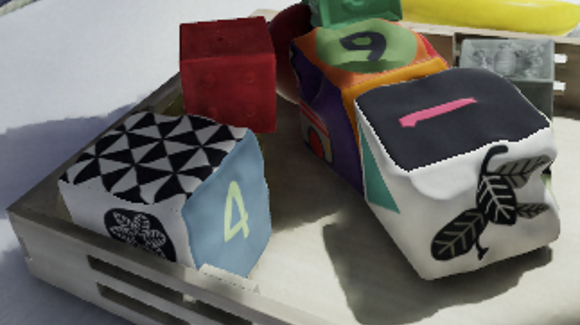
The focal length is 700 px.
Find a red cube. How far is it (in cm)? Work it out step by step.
Location: (228, 51)
Endpoints: (181, 81), (276, 73)
Size in the image = √((276 - 181)² + (81 - 73)²) = 95 px
Physical size ≈ 5.4 cm
Distance = focal length × physical size / size in the image = 700 × 5.4 / 95 = 39.8 cm
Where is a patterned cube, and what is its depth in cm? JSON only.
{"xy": [212, 182], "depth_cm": 34.7}
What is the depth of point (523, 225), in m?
0.343
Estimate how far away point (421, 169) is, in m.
0.320
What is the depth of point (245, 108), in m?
0.409
